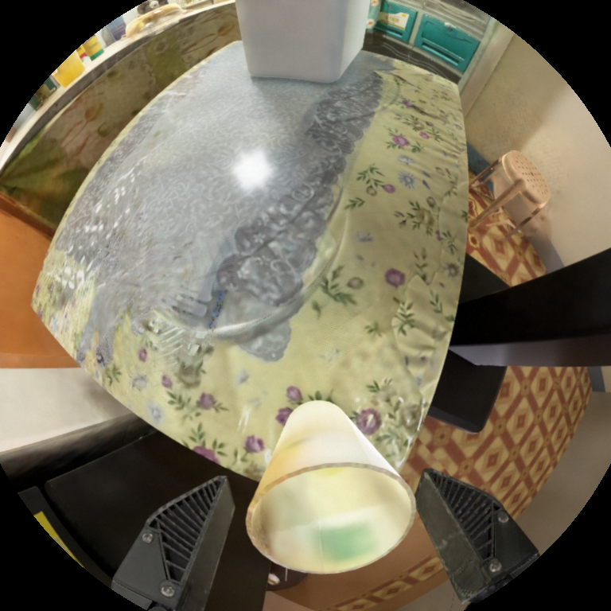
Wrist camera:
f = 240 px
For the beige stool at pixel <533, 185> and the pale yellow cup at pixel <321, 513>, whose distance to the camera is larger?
The beige stool.
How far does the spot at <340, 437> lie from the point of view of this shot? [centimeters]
9.4 cm.
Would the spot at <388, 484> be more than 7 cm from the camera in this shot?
Yes.
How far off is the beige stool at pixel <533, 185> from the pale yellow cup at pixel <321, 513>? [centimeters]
125.3 cm.
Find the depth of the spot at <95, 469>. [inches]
10.0 in.
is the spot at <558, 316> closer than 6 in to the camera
No.
